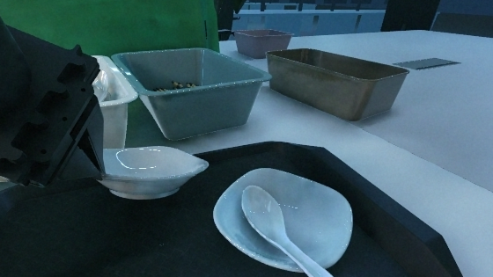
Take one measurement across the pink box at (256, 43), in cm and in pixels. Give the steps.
True size ~ 21.4 cm
Opposite edges: (235, 43), (288, 43)
Apparent size = 288 - 235 = 53 px
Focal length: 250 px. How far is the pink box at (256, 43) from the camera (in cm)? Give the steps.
Depth = focal length * true size / apparent size = 250 * 21.4 / 53 = 100.9 cm
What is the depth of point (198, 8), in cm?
58.7
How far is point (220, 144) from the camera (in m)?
0.420
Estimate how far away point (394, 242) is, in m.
0.241
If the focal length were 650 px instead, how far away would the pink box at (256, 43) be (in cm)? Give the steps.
Depth = focal length * true size / apparent size = 650 * 21.4 / 53 = 262.5 cm
